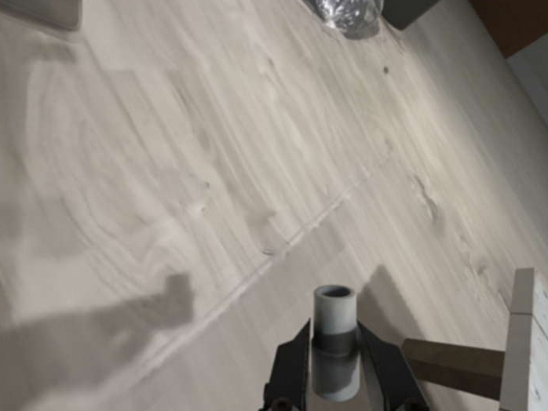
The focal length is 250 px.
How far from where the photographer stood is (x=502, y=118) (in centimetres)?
102.7

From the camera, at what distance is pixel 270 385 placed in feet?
0.280

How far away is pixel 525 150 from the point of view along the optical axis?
104.5 centimetres

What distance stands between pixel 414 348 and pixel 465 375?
3.18 inches

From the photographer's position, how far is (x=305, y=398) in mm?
81

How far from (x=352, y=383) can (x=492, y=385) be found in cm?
30.0

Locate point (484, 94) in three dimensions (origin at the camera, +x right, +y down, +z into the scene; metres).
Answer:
(1.061, -0.552, 1.010)

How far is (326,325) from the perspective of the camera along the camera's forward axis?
11.7 centimetres

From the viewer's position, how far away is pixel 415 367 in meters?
0.364

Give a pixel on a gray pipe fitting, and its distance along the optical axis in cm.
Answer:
[340,343], 11.5 cm

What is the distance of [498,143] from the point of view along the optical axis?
0.893 m

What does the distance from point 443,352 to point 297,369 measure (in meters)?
0.368

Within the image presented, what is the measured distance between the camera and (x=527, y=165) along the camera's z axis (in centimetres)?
98.8

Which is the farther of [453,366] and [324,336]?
[453,366]

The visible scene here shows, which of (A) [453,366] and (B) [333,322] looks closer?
(B) [333,322]

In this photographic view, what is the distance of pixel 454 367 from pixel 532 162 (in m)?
1.397

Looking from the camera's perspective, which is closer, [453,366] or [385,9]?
[453,366]

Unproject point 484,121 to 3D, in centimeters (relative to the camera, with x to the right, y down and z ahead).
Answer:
(92.6, -36.6, 89.3)
